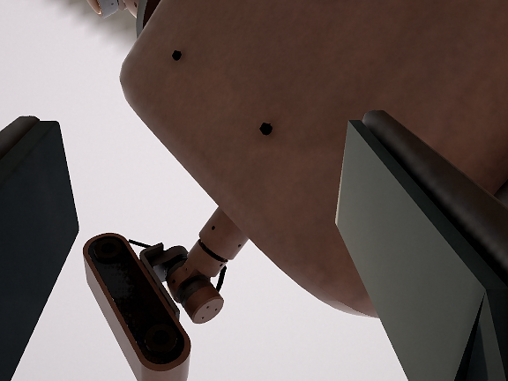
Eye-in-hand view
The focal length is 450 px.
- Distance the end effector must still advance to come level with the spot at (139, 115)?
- About 280 mm
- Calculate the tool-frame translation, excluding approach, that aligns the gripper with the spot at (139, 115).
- Left 57 mm, down 85 mm
